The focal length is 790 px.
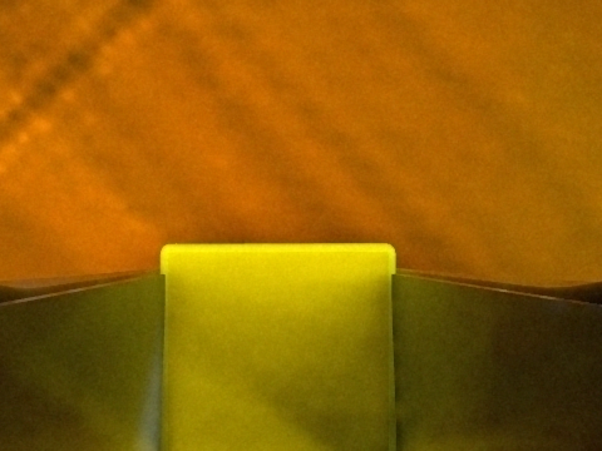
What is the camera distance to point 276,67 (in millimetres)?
128

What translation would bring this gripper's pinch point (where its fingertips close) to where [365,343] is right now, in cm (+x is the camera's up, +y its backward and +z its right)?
(-0.5, 1.8, 1.3)

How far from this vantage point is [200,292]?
0.098m

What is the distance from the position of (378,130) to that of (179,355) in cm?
5.2

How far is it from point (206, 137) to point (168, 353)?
1.69 inches

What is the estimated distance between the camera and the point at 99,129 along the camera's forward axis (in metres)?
0.127

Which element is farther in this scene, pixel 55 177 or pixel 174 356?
pixel 55 177

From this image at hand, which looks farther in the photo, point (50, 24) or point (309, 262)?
point (50, 24)

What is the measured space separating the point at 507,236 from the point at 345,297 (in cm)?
4.2

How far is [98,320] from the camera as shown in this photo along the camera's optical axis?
0.065 metres

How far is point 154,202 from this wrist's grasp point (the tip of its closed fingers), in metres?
0.026

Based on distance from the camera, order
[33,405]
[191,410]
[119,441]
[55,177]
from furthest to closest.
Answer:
[55,177], [191,410], [119,441], [33,405]

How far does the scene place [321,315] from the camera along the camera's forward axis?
0.322ft

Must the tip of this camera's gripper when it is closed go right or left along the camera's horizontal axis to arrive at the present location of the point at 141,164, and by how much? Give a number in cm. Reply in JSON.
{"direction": "left", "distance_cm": 2.1}

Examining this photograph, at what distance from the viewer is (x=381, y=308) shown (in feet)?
0.324

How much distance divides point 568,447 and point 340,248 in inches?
2.08

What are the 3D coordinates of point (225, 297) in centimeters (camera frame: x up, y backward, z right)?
(-0.9, -9.8, -0.9)

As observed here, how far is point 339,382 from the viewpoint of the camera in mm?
98

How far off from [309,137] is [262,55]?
0.015 m

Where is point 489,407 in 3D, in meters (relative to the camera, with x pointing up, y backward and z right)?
(-0.014, -0.063, 0.015)

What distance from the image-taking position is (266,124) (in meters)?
0.128

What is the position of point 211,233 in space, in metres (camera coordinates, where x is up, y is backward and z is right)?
(-0.001, -0.127, -0.014)

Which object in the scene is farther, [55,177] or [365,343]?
[55,177]

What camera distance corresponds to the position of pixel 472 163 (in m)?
0.129

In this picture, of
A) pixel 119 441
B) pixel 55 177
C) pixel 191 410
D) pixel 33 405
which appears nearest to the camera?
pixel 33 405

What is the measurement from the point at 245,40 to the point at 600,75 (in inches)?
2.29
